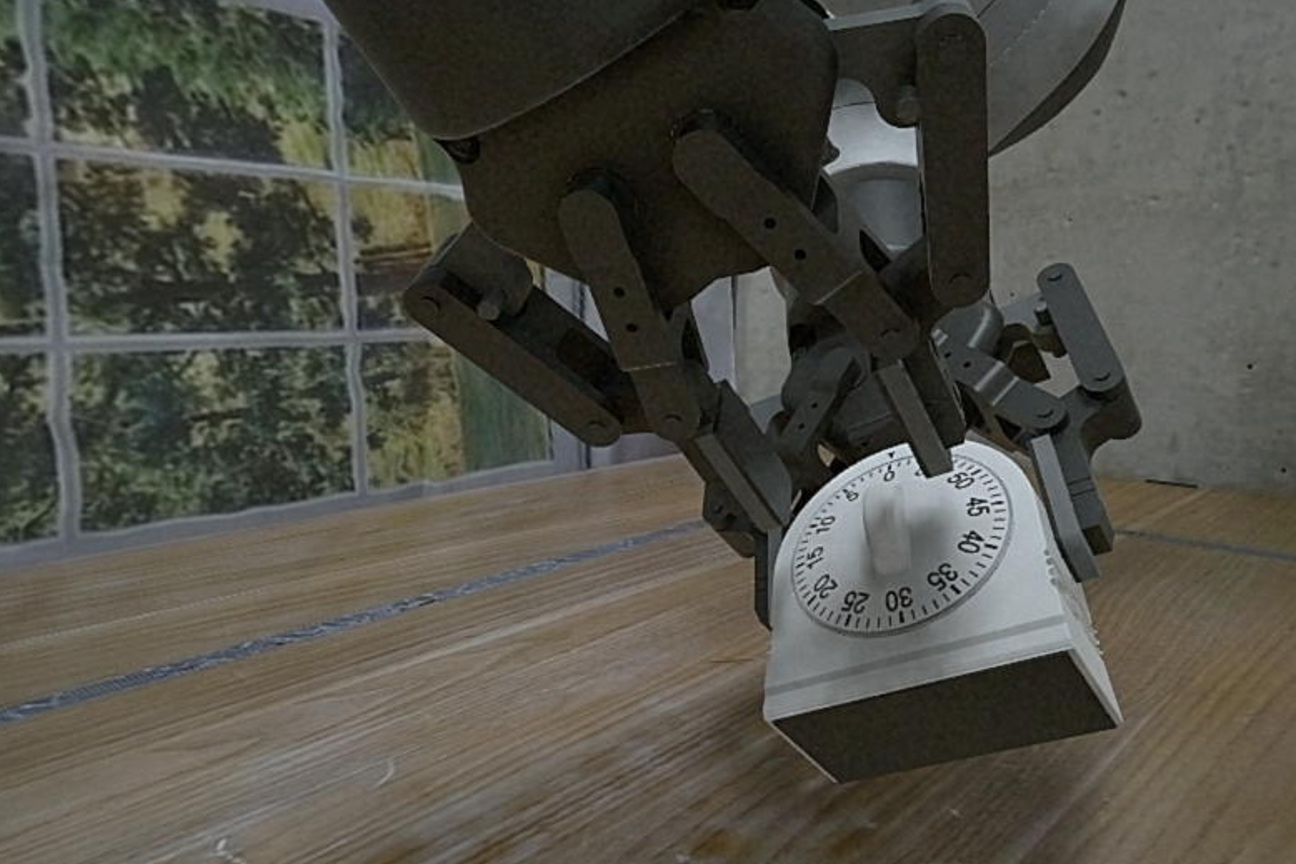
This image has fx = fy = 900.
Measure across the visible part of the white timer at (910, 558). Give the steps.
Physical size: about 9.0 cm
Endpoints: (888, 449), (951, 762)
Size in pixels = sqrt((951 - 888)^2 + (762 - 449)^2) = 319 px
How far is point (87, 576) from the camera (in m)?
0.57
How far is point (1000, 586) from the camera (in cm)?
21.8
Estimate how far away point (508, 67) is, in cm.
14.2
